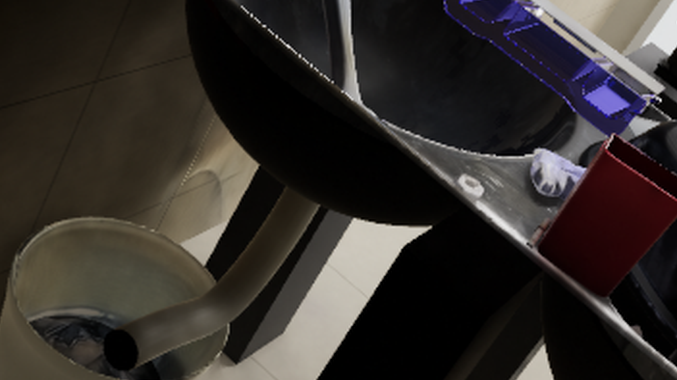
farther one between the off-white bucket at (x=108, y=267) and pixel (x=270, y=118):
the off-white bucket at (x=108, y=267)
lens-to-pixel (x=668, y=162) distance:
1.10 m
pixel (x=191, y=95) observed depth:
1.79 m
